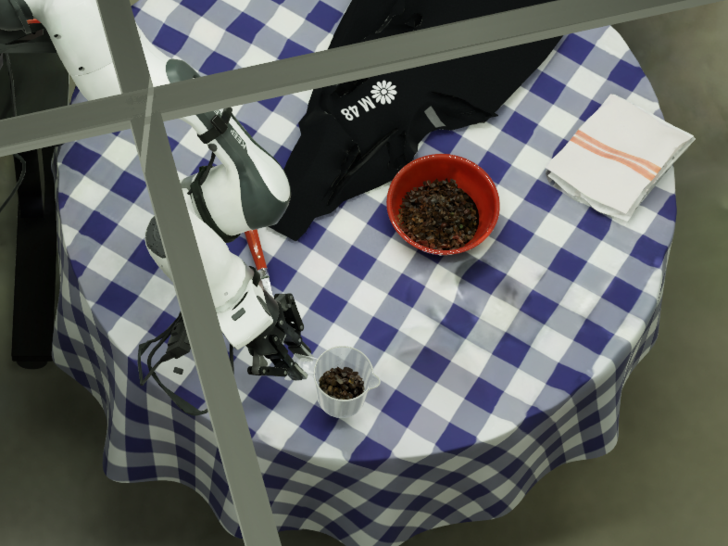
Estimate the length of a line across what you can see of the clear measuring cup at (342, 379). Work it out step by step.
Real span ≈ 10.1 cm
Edges: (325, 350), (360, 409)
Apparent span = √((360 - 325)² + (409 - 350)²) = 69 px
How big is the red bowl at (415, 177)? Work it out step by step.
Real span ≈ 16.5 cm
Edges: (386, 204), (499, 204)
Apparent span = 499 - 386 = 113 px
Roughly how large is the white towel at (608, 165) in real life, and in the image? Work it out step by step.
Real span ≈ 17.8 cm
Edges: (579, 202), (651, 113)
Apparent span = √((651 - 579)² + (202 - 113)²) = 114 px
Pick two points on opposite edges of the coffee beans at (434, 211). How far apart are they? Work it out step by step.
Real span ≈ 11.5 cm
Edges: (413, 189), (465, 244)
Apparent span = √((465 - 413)² + (244 - 189)²) = 76 px
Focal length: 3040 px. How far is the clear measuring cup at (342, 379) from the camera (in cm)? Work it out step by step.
Depth = focal length · real span / apparent span = 3040 · 10.1 / 69 = 445.0 cm
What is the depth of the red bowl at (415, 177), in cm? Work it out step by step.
Depth = focal length · real span / apparent span = 3040 · 16.5 / 113 = 443.9 cm
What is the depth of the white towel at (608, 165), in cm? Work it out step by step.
Depth = focal length · real span / apparent span = 3040 · 17.8 / 114 = 474.7 cm
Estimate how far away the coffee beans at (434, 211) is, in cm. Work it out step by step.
Depth = focal length · real span / apparent span = 3040 · 11.5 / 76 = 460.0 cm
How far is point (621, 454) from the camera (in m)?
5.136
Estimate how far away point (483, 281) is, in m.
4.440
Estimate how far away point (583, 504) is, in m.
5.098
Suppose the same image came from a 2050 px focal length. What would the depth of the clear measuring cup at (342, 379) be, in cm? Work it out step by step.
Depth = focal length · real span / apparent span = 2050 · 10.1 / 69 = 300.1 cm
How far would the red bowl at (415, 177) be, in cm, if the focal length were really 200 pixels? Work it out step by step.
Depth = focal length · real span / apparent span = 200 · 16.5 / 113 = 29.2 cm
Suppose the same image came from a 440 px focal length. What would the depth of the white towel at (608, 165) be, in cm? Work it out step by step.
Depth = focal length · real span / apparent span = 440 · 17.8 / 114 = 68.7 cm
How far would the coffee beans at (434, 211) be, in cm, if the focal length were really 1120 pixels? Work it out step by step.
Depth = focal length · real span / apparent span = 1120 · 11.5 / 76 = 169.5 cm
